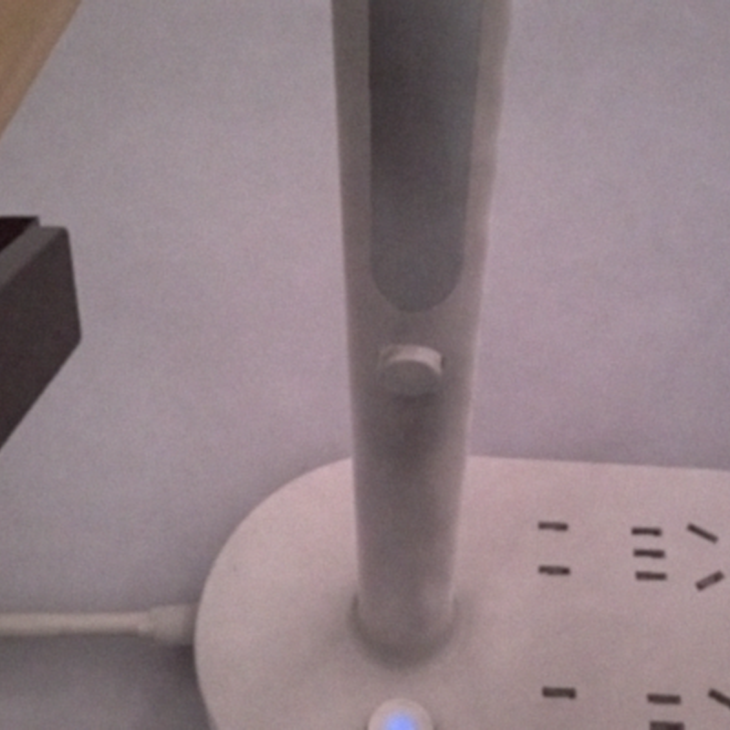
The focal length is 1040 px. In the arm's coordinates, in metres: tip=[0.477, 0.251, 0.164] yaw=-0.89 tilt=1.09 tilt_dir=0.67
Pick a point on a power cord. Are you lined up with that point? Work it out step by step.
Power cord: pixel (8, 630)
Where the gripper would land if it went straight down: below the picture
Gap right in the picture: about -0.097 m
Gap up in the picture: about 0.047 m
Picture right, in the arm's axes = (cos(yaw), sin(yaw)) = (cos(-0.89), sin(-0.89)) = (0.629, -0.777)
Picture up, in the arm's axes = (-sin(yaw), cos(yaw)) = (0.777, 0.629)
Move = gap right * picture right + gap up * picture up = -0.097 * (0.629, -0.777) + 0.047 * (0.777, 0.629) = (-0.024, 0.105) m
Target = tip + move = (0.477, 0.251) + (-0.024, 0.105) = (0.453, 0.356) m
Distance to move = sqrt((-0.024)^2 + 0.105^2) = 0.108 m
Lined up (within 0.02 m)? 0.108 >= 0.02, so no
